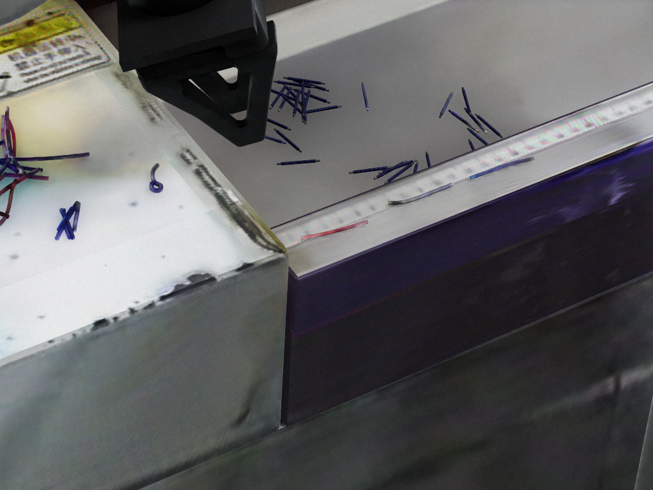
In three-dimensional space, how far apart are pixel (1, 346) and pixel (131, 246)? Measure in feet.
0.3
Pixel (110, 247) is how far from the camera? Measure in feet.
4.2
Give the depth of pixel (483, 207) relative to the camera. Measure in feet.
4.4
How far away from the viewer does pixel (131, 246) sit? Measure in feet.
4.2
Need depth of pixel (150, 23) from the camera. Measure in feet.
3.9
what is distance of pixel (131, 436) to the camera
Measure in feet.
4.3
